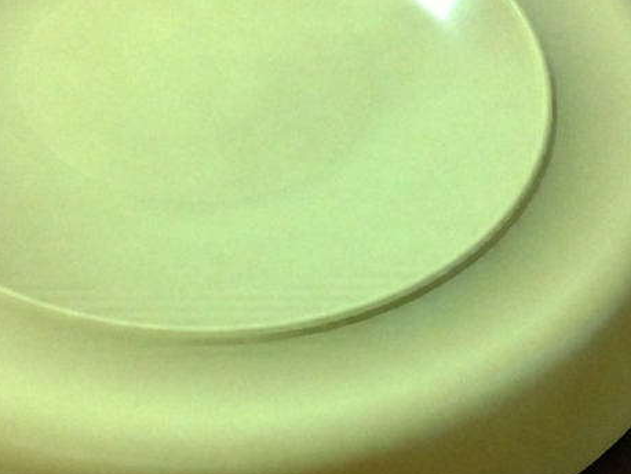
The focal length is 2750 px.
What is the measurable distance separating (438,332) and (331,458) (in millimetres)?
29

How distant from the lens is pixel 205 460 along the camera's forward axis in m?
0.410

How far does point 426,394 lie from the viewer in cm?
42.0

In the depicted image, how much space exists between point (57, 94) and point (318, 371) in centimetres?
7.5

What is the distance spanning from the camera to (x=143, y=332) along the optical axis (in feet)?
1.390

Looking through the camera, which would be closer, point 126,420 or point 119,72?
point 126,420

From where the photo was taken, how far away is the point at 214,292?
1.419 ft

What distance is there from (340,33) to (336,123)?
23 mm

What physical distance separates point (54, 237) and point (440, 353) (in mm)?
65

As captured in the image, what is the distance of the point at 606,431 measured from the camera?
0.440 meters

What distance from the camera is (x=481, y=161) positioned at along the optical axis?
1.501 ft

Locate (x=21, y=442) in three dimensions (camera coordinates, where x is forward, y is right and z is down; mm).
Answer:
(411, -44, 31)

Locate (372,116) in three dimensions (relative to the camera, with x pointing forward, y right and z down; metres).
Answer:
(0.464, 0.010, -0.020)

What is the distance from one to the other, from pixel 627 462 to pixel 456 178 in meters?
0.054

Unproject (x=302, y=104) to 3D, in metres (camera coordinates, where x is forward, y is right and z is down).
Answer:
(0.465, -0.002, -0.023)

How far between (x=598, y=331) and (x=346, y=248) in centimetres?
4.2

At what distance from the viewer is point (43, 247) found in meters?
0.437

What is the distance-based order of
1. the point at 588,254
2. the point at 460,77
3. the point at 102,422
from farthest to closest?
the point at 460,77
the point at 588,254
the point at 102,422

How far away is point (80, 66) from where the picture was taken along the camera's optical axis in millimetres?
469

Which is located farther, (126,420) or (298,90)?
(298,90)

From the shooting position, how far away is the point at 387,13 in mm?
484

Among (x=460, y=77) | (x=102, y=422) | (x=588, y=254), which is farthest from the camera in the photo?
(x=460, y=77)

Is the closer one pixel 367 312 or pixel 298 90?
pixel 367 312
